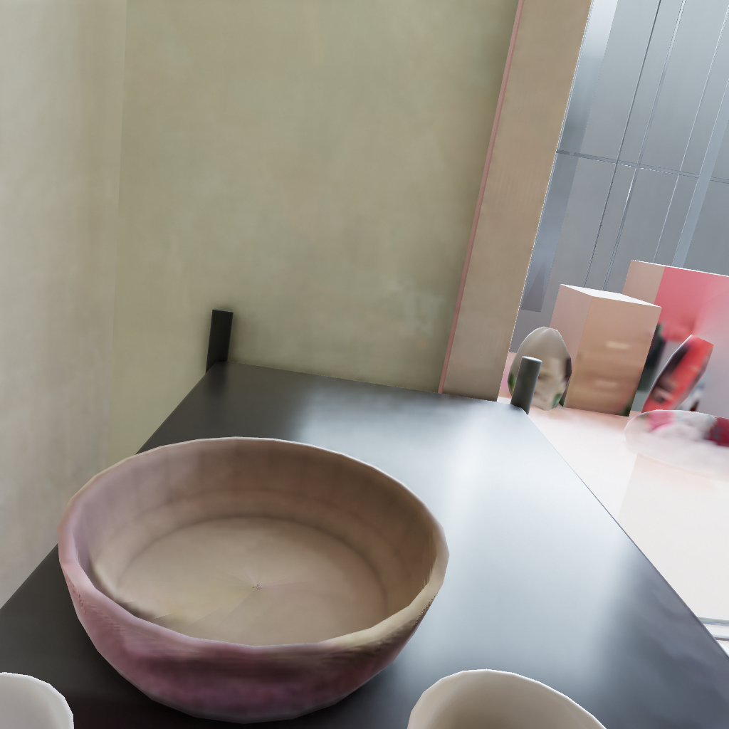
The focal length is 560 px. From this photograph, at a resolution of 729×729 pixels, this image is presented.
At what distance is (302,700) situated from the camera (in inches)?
8.31

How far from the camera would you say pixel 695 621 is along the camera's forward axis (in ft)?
1.088

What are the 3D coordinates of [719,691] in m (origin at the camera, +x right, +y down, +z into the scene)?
(0.177, 0.164, 0.280)

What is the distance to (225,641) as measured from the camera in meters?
0.253

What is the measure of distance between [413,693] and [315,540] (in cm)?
11.1

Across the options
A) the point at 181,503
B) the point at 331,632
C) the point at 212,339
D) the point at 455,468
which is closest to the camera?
the point at 331,632

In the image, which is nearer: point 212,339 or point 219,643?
point 219,643

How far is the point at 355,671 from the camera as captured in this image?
0.217 metres

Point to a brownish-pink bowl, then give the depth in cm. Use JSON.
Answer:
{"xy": [186, 586], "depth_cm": 28.3}

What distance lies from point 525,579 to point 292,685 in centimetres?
18.9

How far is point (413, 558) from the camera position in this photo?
300 millimetres

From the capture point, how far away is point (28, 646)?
9.44 inches

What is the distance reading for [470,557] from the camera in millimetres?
359

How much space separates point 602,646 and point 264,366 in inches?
18.78

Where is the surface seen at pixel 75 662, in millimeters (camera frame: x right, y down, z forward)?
(-122, 126, 236)

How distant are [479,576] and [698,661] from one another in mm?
120

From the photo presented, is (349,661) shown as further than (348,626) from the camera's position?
No

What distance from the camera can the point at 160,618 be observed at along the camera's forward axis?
10.21 inches
